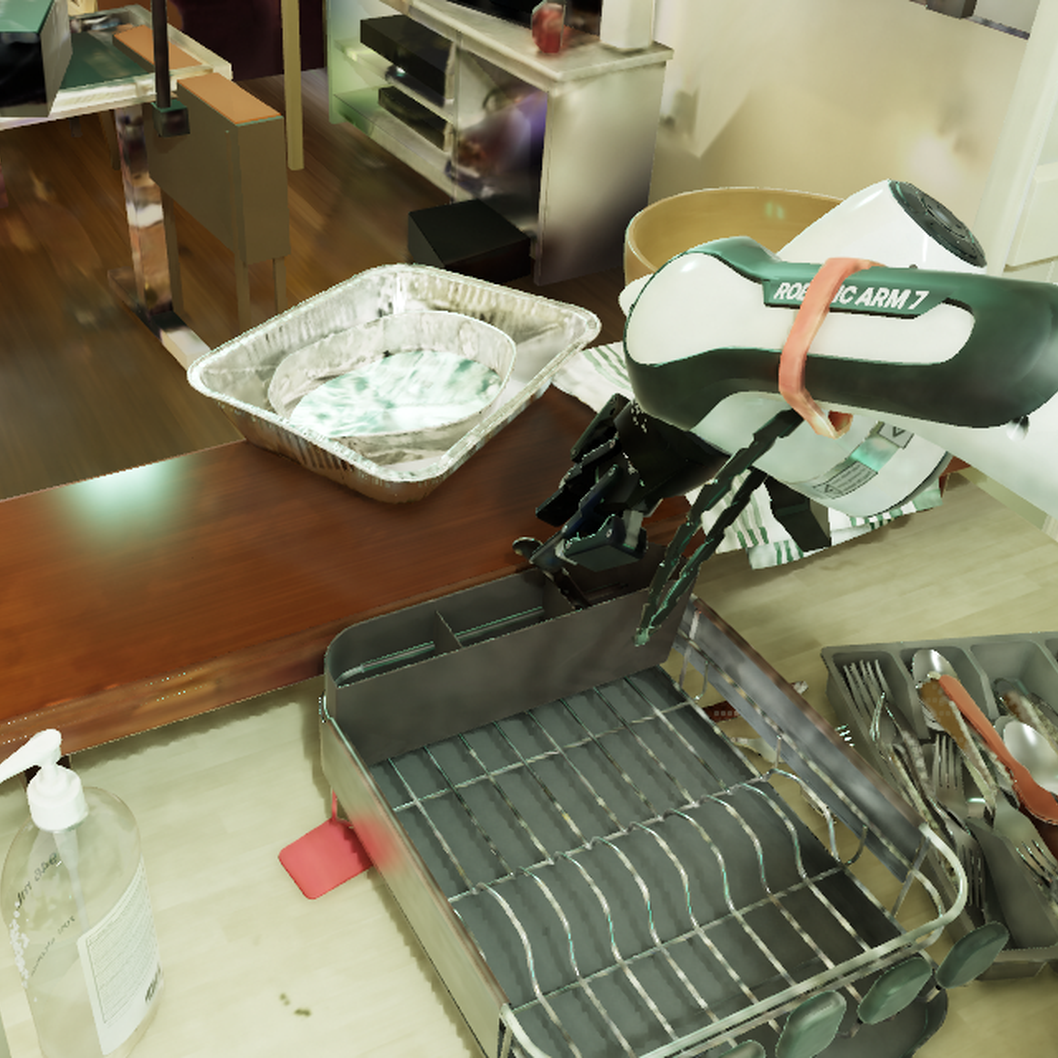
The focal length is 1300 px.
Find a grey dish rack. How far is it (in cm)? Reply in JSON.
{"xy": [660, 924], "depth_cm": 91.1}
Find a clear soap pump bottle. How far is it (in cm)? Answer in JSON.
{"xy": [75, 961], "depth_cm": 76.4}
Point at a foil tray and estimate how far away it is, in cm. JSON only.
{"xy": [233, 381], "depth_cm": 114.3}
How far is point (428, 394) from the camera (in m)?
1.16
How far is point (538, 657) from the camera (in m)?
0.97
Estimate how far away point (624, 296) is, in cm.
80.8
